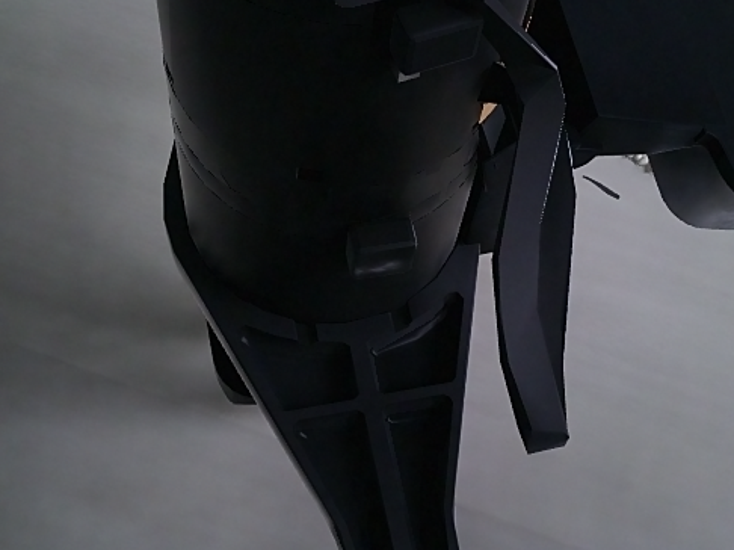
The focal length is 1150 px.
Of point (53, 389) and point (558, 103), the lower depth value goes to point (558, 103).
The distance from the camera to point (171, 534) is 31.6 cm.
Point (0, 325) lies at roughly 34.0 cm from the camera.
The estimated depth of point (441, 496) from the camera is 21.4 cm.
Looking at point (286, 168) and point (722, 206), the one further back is point (722, 206).
